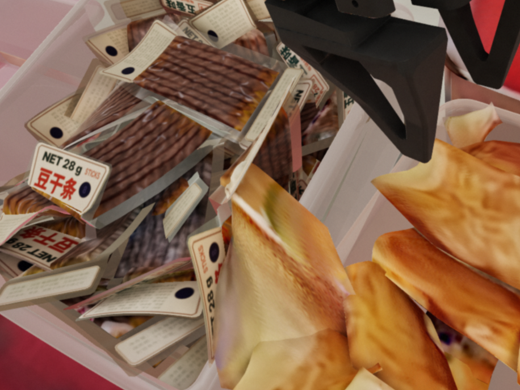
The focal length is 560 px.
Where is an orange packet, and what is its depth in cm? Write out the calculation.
Position in the image: (460, 201)
Opposite edges: (463, 262), (508, 172)
Size in the image = sqrt((508 - 463)^2 + (262 - 172)^2) = 101 px
Actual size: about 5.4 cm
Distance = focal length * actual size / size in the image = 560 * 5.4 / 101 = 29.9 cm
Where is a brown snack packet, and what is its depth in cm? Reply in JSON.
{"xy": [92, 187], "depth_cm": 32.5}
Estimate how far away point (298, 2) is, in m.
0.194
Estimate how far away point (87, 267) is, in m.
0.317
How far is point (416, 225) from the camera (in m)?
0.307
